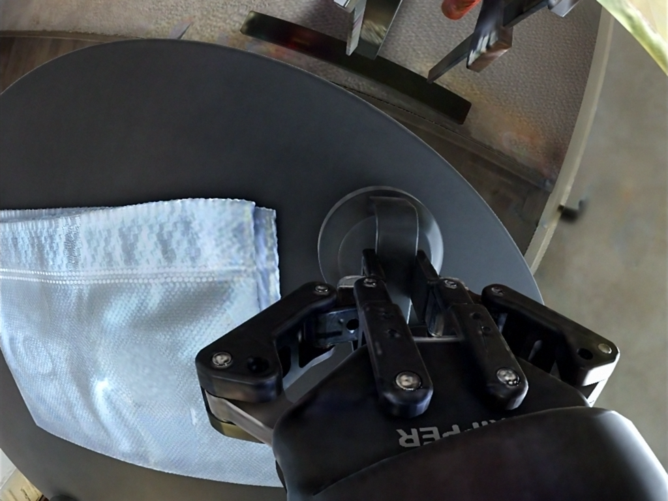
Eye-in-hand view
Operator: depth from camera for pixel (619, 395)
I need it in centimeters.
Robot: I'd say 49.7 centimeters.
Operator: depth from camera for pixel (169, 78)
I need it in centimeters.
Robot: I'd say 21.4 centimeters.
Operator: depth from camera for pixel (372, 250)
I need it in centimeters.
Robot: I'd say 16.0 centimeters.
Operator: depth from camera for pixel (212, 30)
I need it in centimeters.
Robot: I'd say 83.8 centimeters.
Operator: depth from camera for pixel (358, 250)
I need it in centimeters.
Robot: I'd say 18.5 centimeters.
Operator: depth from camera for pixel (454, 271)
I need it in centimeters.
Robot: I'd say 25.7 centimeters.
